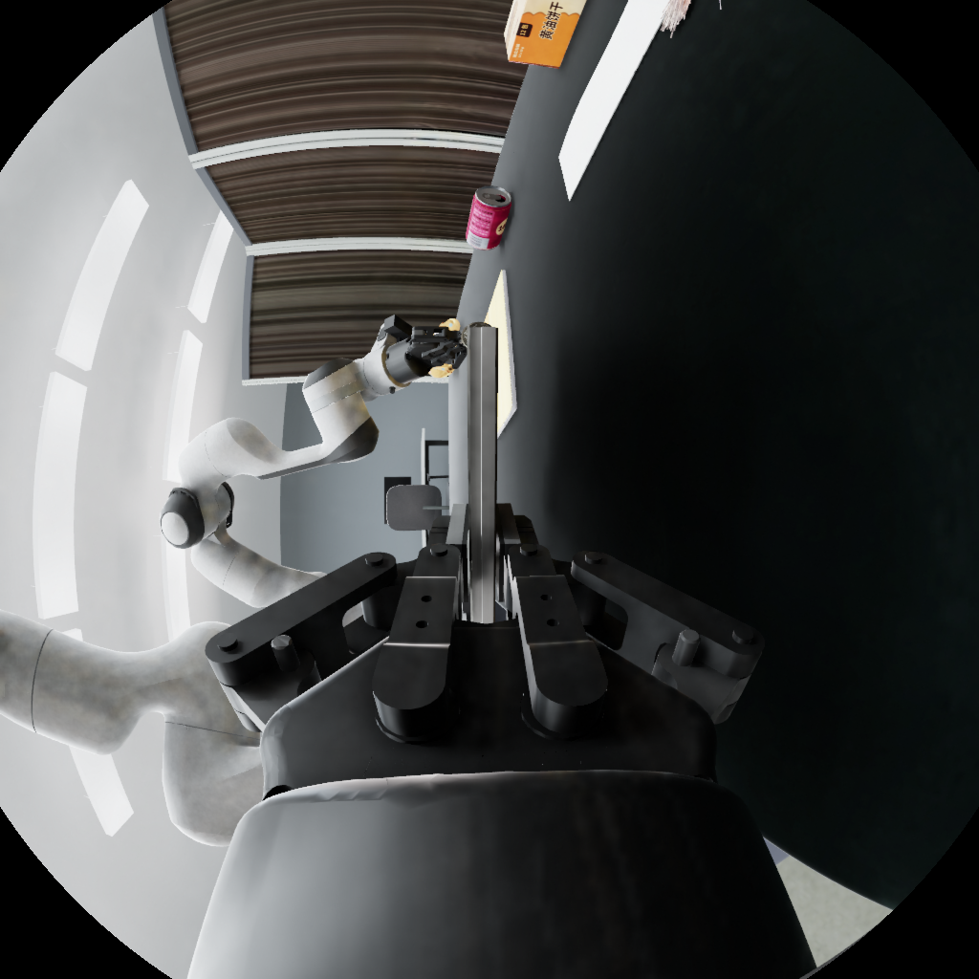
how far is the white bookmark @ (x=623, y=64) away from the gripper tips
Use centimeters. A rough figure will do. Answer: About 30 centimeters
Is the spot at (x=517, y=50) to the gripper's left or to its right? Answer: Right
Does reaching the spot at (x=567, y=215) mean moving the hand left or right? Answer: Right
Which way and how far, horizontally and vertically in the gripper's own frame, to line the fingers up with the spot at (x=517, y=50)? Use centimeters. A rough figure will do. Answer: Right: 4 centimeters, up: 39 centimeters
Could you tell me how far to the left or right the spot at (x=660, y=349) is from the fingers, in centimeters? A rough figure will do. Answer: Right: 9 centimeters
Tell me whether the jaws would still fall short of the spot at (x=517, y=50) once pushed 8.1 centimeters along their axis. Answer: Yes
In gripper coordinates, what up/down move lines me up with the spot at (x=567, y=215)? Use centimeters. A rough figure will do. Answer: Up: 19 centimeters
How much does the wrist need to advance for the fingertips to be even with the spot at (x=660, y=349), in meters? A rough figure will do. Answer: About 0.05 meters
